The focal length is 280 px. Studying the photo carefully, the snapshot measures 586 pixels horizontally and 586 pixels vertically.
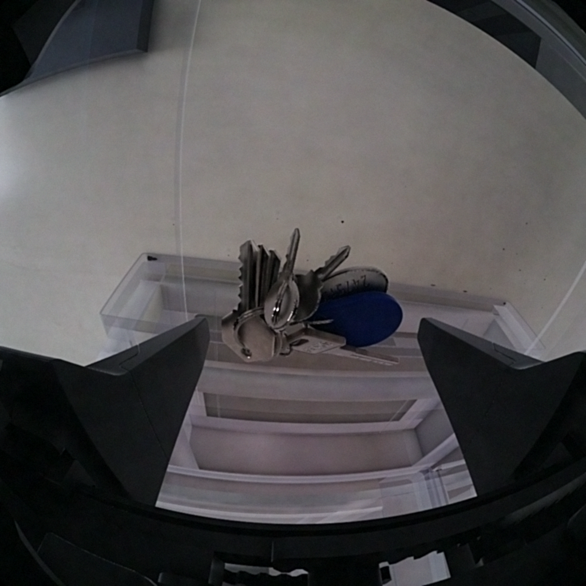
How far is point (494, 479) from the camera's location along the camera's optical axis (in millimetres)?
55

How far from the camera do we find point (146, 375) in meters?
0.066

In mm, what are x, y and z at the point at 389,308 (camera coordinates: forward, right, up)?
(107, 38, -6)

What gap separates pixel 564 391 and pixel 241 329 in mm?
107

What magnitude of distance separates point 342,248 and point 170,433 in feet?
0.277

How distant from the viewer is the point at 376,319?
110 millimetres

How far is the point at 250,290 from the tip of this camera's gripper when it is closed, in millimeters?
31

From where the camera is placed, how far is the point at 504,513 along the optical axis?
0.074 feet

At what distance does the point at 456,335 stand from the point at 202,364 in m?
0.092

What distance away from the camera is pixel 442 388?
0.291 feet

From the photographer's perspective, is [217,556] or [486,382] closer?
[217,556]

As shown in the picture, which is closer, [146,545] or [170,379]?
[146,545]

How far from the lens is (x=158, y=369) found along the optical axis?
0.071 m

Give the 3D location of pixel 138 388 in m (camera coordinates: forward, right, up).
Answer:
(0.061, -0.039, -0.024)

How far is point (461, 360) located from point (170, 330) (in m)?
0.097

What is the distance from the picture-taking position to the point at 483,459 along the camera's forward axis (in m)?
0.062

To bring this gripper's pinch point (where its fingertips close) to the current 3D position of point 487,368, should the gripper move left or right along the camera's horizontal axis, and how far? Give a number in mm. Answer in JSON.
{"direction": "right", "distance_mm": 47}

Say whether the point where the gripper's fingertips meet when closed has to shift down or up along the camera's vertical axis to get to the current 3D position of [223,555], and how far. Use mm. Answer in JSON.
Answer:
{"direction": "down", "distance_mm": 28}

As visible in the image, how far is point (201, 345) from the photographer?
101 millimetres

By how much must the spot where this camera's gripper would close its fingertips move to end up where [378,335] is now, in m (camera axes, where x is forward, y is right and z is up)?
(0.007, 0.028, -0.003)

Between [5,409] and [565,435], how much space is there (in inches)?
4.35

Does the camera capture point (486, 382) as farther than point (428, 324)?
No

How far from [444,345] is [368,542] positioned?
0.260 feet

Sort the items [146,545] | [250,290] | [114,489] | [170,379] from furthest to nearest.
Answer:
[250,290]
[170,379]
[114,489]
[146,545]

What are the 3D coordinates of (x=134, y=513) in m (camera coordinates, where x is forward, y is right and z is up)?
(0.035, -0.029, -0.041)

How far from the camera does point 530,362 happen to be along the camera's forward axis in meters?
0.058

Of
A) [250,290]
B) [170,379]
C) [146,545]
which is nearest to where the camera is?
[146,545]
